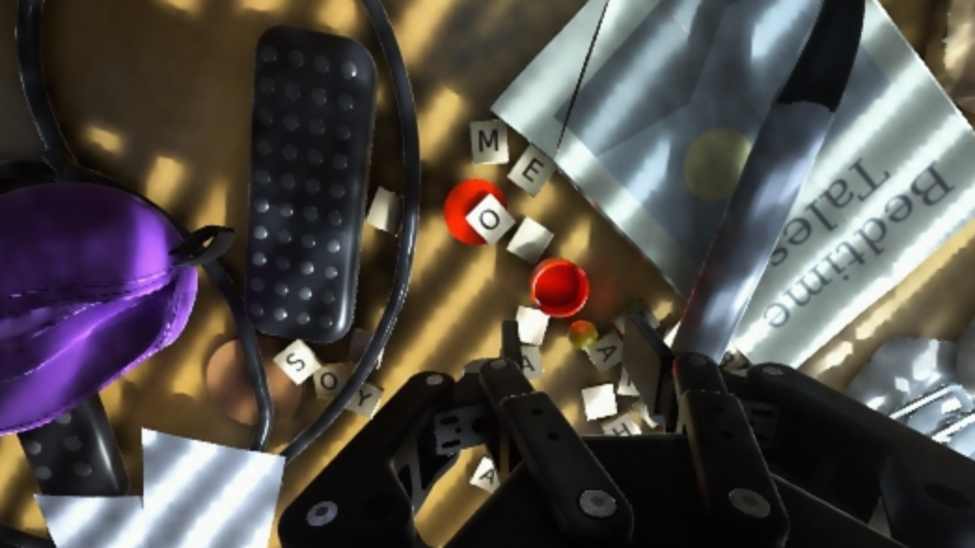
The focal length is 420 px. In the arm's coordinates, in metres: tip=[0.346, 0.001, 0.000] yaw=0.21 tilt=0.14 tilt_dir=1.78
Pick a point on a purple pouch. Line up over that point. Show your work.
Purple pouch: at (40, 317)
Spot straight below the gripper: (549, 302)
Error right in the picture ≈ -0.240 m
Error up in the picture ≈ 0.008 m (measured in the arm's xy plane; from this camera angle, the point appears below the landing spot)
Picture right, in the arm's axes = (cos(yaw), sin(yaw)) = (cos(0.21), sin(0.21)) = (0.978, 0.208)
Picture up, in the arm's axes = (-sin(yaw), cos(yaw)) = (-0.208, 0.978)
Move = error right * picture right + error up * picture up = -0.240 * (0.978, 0.208) + 0.008 * (-0.208, 0.978) = (-0.236, -0.042) m
New position = tip + move = (0.346, 0.001) + (-0.236, -0.042) = (0.110, -0.041) m
Distance to move = sqrt((-0.236)^2 + (-0.042)^2) = 0.240 m
Lined up to begin with (within 0.02 m)? 0.240 >= 0.02, so no
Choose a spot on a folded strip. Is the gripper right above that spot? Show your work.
Folded strip: at (230, 519)
Spot straight below the gripper: (549, 302)
Error right in the picture ≈ -0.191 m
Error up in the picture ≈ -0.125 m
Picture right, in the arm's axes = (cos(yaw), sin(yaw)) = (cos(0.21), sin(0.21)) = (0.978, 0.208)
Picture up, in the arm's axes = (-sin(yaw), cos(yaw)) = (-0.208, 0.978)
Move = error right * picture right + error up * picture up = -0.191 * (0.978, 0.208) + (-0.125) * (-0.208, 0.978) = (-0.161, -0.162) m
New position = tip + move = (0.346, 0.001) + (-0.161, -0.162) = (0.185, -0.161) m
Distance to move = sqrt((-0.161)^2 + (-0.162)^2) = 0.228 m
Lined up (within 0.02 m)? 0.228 >= 0.02, so no
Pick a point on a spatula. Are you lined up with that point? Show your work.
Spatula: at (720, 276)
Spot straight below the gripper: (549, 302)
Error right in the picture ≈ 0.072 m
Error up in the picture ≈ 0.019 m
Picture right, in the arm's axes = (cos(yaw), sin(yaw)) = (cos(0.21), sin(0.21)) = (0.978, 0.208)
Picture up, in the arm's axes = (-sin(yaw), cos(yaw)) = (-0.208, 0.978)
Move = error right * picture right + error up * picture up = 0.072 * (0.978, 0.208) + 0.019 * (-0.208, 0.978) = (0.066, 0.034) m
New position = tip + move = (0.346, 0.001) + (0.066, 0.034) = (0.412, 0.035) m
Distance to move = sqrt(0.066^2 + 0.034^2) = 0.074 m
Lined up (within 0.02 m)? 0.074 >= 0.02, so no
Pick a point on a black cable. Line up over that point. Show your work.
Black cable: at (58, 166)
Spot straight below the gripper: (549, 302)
Error right in the picture ≈ -0.246 m
Error up in the picture ≈ 0.077 m
Picture right, in the arm's axes = (cos(yaw), sin(yaw)) = (cos(0.21), sin(0.21)) = (0.978, 0.208)
Picture up, in the arm's axes = (-sin(yaw), cos(yaw)) = (-0.208, 0.978)
Move = error right * picture right + error up * picture up = -0.246 * (0.978, 0.208) + 0.077 * (-0.208, 0.978) = (-0.257, 0.024) m
New position = tip + move = (0.346, 0.001) + (-0.257, 0.024) = (0.089, 0.025) m
Distance to move = sqrt((-0.257)^2 + 0.024^2) = 0.258 m
Lined up to begin with (within 0.02 m)? 0.258 >= 0.02, so no
